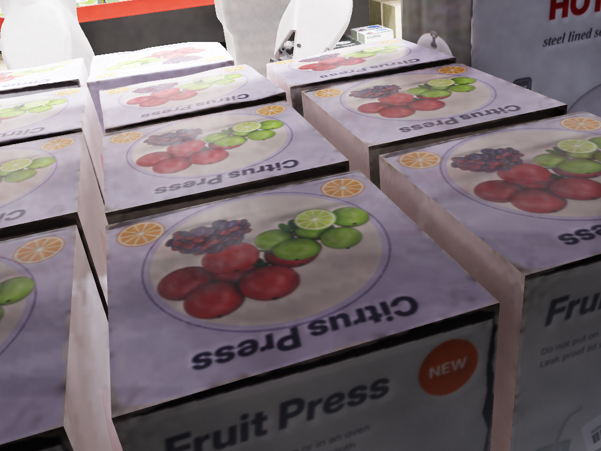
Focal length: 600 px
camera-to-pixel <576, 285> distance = 0.179 metres
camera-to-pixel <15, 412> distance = 0.145 metres
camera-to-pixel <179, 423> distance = 0.152 metres
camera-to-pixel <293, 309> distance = 0.175 metres
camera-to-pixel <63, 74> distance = 0.475 metres
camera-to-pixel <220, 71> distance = 0.446 metres
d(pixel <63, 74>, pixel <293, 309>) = 0.379 metres
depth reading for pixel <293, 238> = 0.211 metres
